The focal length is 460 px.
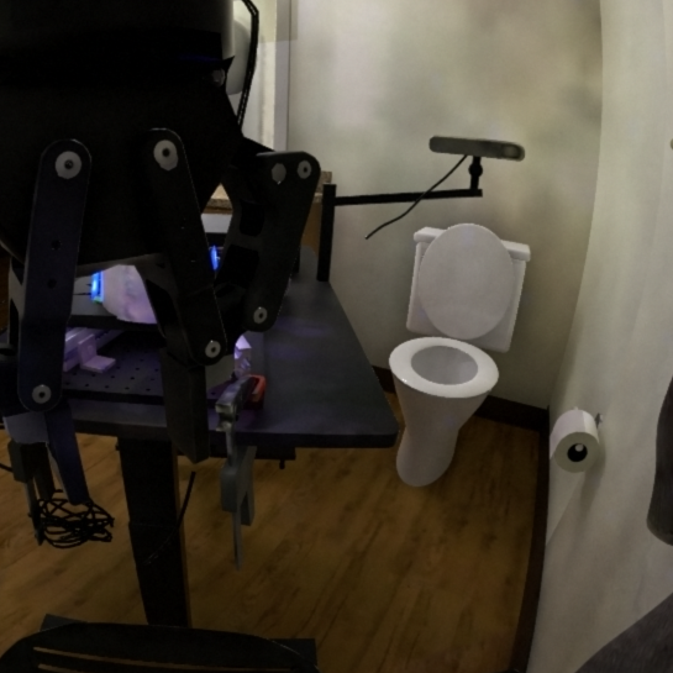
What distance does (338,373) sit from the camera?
2.052 feet

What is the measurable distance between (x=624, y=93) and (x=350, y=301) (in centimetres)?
142.8

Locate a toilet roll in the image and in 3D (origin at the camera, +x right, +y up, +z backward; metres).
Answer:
[583,429], at (0.545, -0.200, -0.909)

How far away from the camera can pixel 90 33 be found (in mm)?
65

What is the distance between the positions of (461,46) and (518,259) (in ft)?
2.833

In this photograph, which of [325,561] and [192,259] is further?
[325,561]

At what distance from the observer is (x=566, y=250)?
5.488 feet

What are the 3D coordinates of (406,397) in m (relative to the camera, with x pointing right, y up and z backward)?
(0.218, -0.184, -1.408)

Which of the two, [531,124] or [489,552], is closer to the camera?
[489,552]

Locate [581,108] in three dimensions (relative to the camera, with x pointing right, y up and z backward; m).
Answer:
(0.974, 0.833, -1.466)

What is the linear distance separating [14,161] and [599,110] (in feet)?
6.313

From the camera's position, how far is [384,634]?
0.983 m

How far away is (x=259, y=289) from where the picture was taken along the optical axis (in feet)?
0.460

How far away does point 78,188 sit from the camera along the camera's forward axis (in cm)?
8.7

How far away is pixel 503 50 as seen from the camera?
1.497 meters

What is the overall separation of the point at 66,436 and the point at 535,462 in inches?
74.46

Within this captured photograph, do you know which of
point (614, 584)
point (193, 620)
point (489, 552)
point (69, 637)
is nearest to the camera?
point (69, 637)

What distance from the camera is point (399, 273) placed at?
1976 mm
